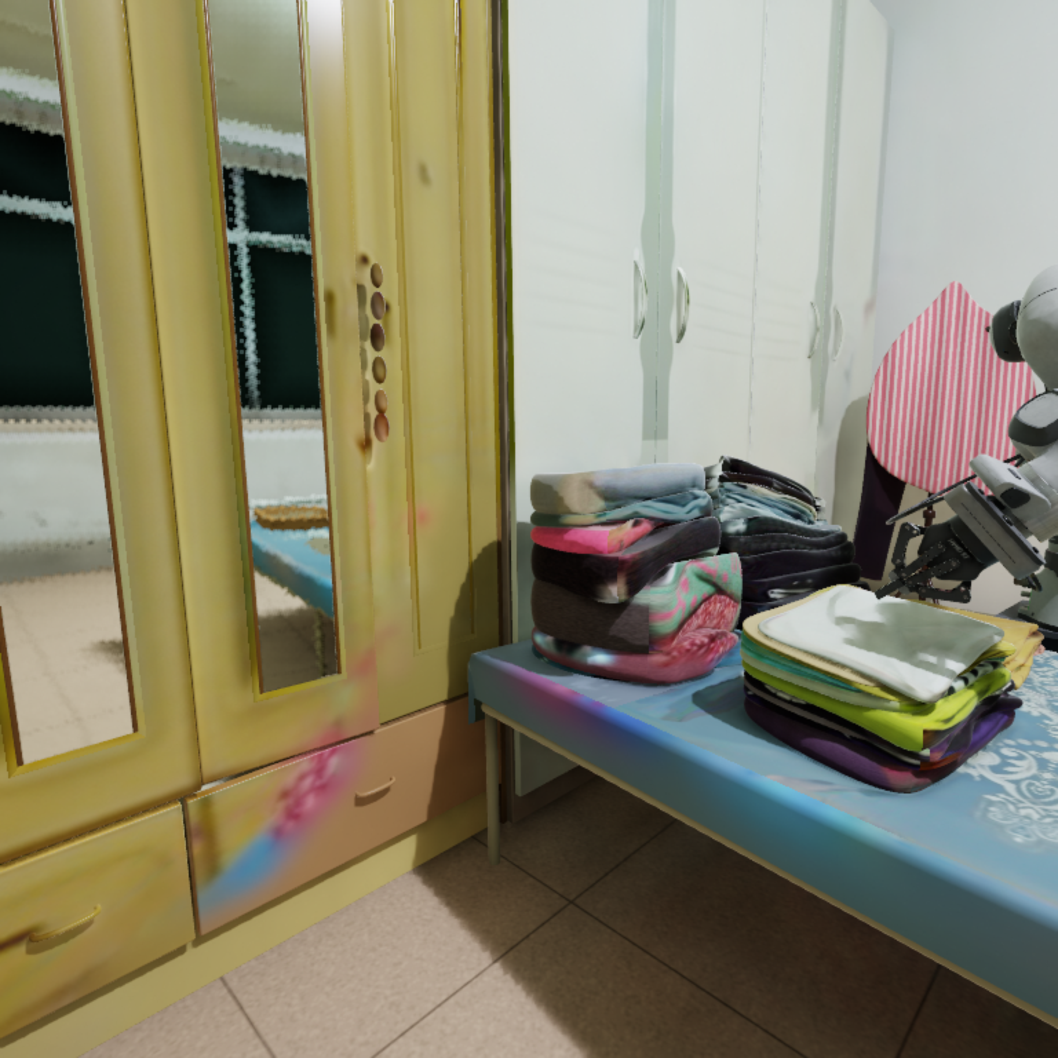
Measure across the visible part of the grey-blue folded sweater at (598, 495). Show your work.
Actual span ≈ 32.7 cm
Edge pixels: (530, 498), (706, 491)
Apparent span = sqrt((706 - 530)^2 + (498 - 491)^2) = 176 px
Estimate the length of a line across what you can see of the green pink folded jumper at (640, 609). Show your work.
Actual span ≈ 37.4 cm
Edge pixels: (534, 624), (740, 596)
Apparent span = sqrt((740 - 534)^2 + (624 - 596)^2) = 208 px
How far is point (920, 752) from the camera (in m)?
0.735
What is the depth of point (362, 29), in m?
1.008
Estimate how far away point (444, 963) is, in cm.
105.0
